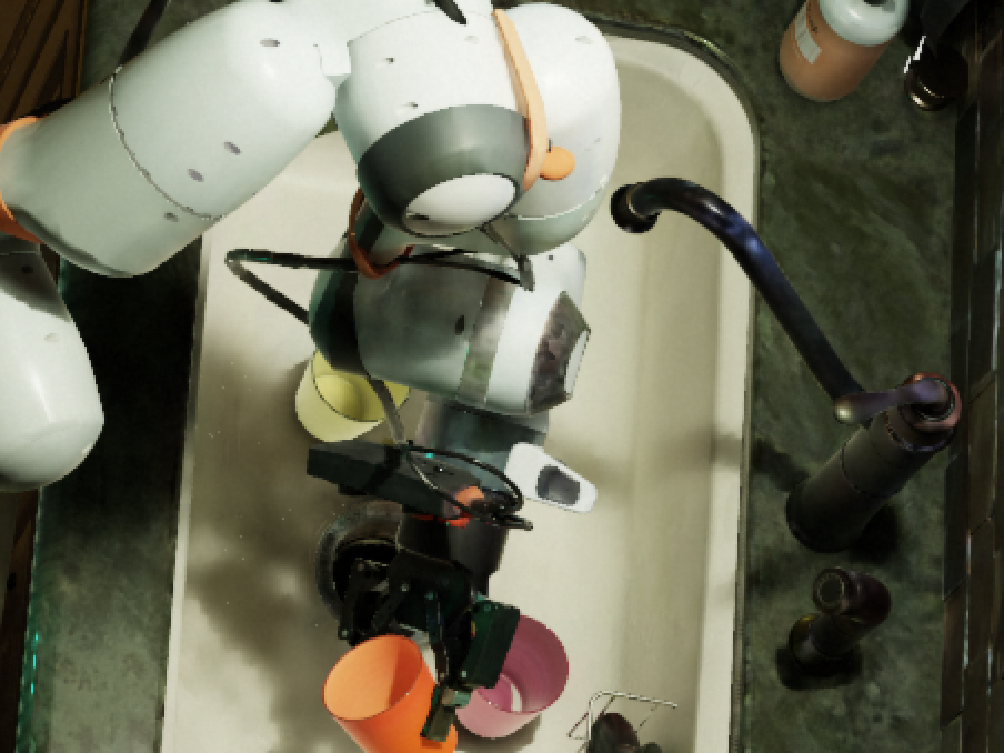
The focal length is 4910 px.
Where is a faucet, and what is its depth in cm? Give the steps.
Pixel: (849, 498)
Opposite edges: (841, 447), (891, 497)
Span in pixels = √((891 − 841)² + (497 − 447)²) = 71 px
Physical span ≈ 4.8 cm
Distance from the camera = focal length × physical span ÷ span in pixels = 4910 × 4.8 ÷ 71 = 331.9 cm
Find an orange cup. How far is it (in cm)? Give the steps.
Pixel: (385, 700)
Opposite edges: (357, 743), (430, 675)
Span in pixels = √((430 − 357)² + (743 − 675)²) = 100 px
Physical span ≈ 6.9 cm
Distance from the camera = focal length × physical span ÷ span in pixels = 4910 × 6.9 ÷ 100 = 338.8 cm
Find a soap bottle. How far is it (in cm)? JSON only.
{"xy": [847, 34], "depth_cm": 347.5}
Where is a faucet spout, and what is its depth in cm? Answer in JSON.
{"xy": [778, 292], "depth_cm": 325.4}
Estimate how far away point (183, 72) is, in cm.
287.6
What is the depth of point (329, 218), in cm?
369.5
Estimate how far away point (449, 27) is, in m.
2.886
